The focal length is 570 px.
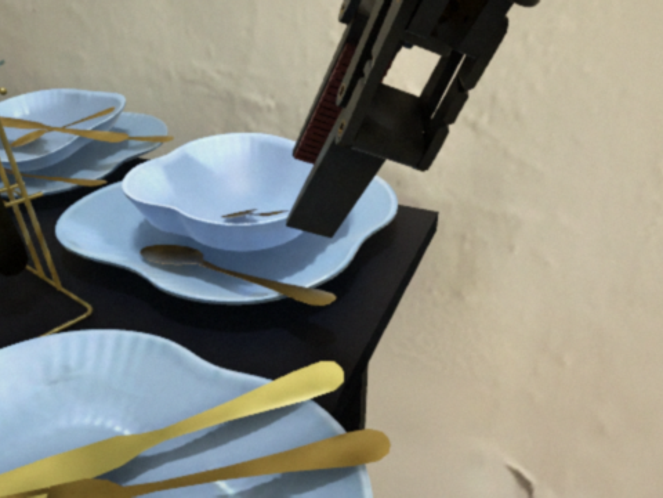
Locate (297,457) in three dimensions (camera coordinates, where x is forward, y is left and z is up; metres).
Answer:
(0.271, 0.016, -0.098)

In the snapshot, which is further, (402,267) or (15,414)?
(402,267)

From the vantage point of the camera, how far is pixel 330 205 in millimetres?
249

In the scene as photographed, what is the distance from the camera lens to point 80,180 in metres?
0.545

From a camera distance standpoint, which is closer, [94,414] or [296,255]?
[94,414]

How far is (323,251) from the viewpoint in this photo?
470mm

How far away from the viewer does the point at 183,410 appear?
0.317 m

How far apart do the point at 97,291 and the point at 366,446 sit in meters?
0.255

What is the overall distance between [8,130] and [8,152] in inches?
14.11

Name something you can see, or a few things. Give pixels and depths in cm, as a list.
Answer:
- gold knife (83, 466): 27.9 cm

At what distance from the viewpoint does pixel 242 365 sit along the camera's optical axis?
36.2 cm

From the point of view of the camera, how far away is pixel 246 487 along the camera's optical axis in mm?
282

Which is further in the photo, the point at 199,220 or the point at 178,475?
the point at 199,220

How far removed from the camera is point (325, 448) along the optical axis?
0.897 feet

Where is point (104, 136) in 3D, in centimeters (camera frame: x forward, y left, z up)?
(58.2, 22.7, 11.2)

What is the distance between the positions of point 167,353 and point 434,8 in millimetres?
255

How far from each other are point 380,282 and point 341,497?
0.667ft

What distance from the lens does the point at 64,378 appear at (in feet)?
1.105
